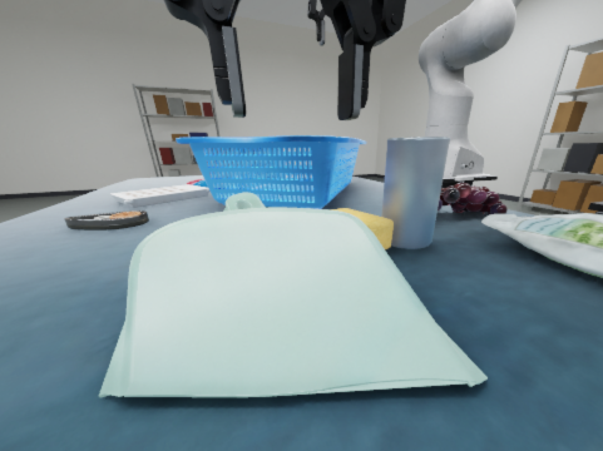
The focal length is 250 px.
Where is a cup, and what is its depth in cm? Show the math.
Position in the image: (421, 154)
Endpoints: (409, 249), (419, 136)
Size in the image = √((419 − 409)² + (249 − 136)²) = 113 px
Real size ≈ 9.8 cm
Depth = focal length × real size / size in the image = 250 × 9.8 / 113 = 21.7 cm
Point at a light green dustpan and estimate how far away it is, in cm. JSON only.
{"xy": [232, 332], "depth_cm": 10.5}
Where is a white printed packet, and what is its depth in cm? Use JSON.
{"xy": [186, 191], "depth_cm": 47.7}
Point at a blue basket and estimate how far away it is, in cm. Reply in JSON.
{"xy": [327, 158], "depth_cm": 34.0}
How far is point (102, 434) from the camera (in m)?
0.09
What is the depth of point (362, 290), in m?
0.12
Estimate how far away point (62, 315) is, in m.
0.15
